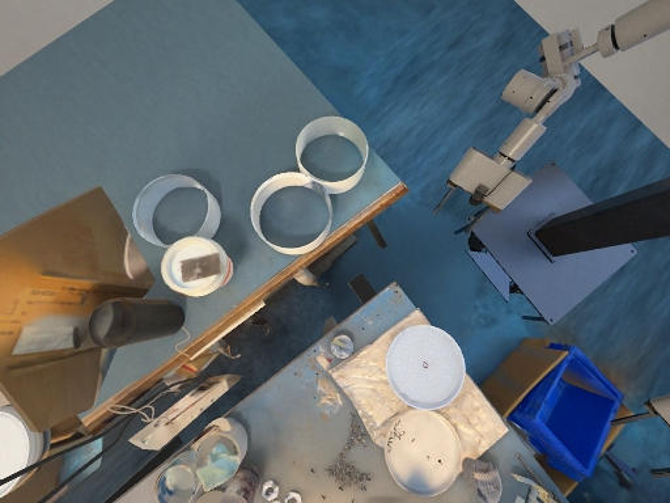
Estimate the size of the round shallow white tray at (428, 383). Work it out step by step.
Physical size ≈ 17.9 cm
Opposite edges: (397, 395), (453, 339)
Size in pixels = sqrt((453 - 397)^2 + (395 - 339)^2) = 79 px
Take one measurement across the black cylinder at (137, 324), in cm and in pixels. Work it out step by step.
Physical size ≈ 8.1 cm
Opposite edges: (137, 298), (137, 342)
Size in pixels = 342 - 298 = 44 px
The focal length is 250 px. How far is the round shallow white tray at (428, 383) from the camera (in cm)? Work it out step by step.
Distance = focal length * physical size / size in pixels = 250 * 17.9 / 79 = 56.6 cm
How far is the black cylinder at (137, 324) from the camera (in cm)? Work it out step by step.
Distance = focal length * physical size / size in pixels = 250 * 8.1 / 44 = 46.0 cm
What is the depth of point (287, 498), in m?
0.536
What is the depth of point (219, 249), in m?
0.526
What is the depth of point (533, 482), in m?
0.547
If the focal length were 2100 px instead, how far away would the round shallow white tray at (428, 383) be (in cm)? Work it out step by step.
Distance = focal length * physical size / size in pixels = 2100 * 17.9 / 79 = 475.8 cm
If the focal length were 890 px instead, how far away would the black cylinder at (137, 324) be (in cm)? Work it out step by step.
Distance = focal length * physical size / size in pixels = 890 * 8.1 / 44 = 163.8 cm
